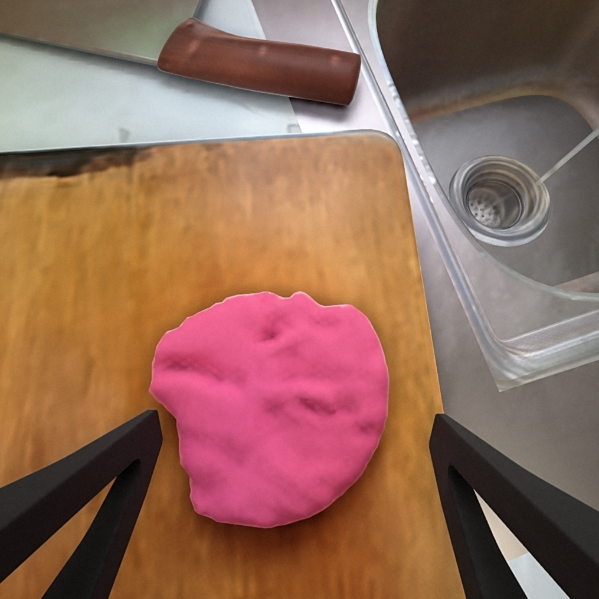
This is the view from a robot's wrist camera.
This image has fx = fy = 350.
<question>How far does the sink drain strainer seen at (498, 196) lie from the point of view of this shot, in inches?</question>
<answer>Approx. 17.1 inches</answer>
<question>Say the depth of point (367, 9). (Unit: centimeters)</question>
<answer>Approx. 24.9 centimeters</answer>
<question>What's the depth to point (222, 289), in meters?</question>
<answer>Approx. 0.152 meters</answer>
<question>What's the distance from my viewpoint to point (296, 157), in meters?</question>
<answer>Approx. 0.168 meters</answer>
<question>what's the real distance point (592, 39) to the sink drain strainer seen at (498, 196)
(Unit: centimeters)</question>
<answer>Approx. 18.1 centimeters</answer>
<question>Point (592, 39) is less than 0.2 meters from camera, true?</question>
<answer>No</answer>
